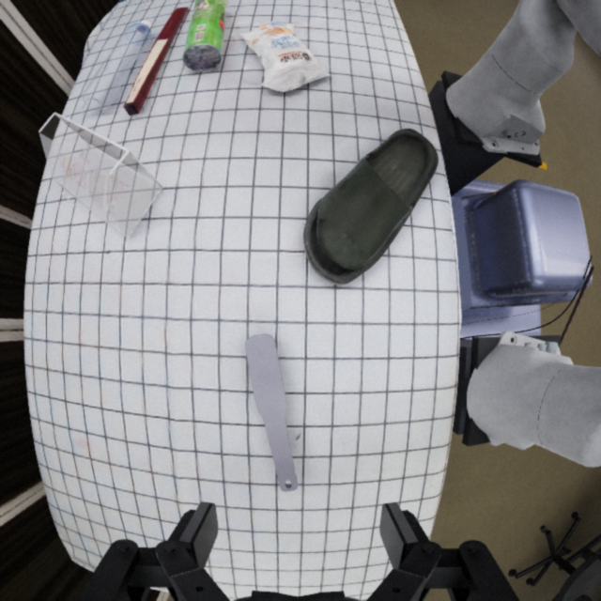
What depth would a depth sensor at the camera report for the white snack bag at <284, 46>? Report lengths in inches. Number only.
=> 15.3
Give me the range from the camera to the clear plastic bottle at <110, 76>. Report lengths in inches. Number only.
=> 14.2
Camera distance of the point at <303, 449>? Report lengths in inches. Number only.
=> 15.4
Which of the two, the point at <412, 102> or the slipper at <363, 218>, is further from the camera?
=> point at <412, 102>
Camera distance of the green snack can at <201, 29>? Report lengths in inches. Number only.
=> 14.0
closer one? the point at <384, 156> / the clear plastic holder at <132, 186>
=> clear plastic holder at <132, 186>
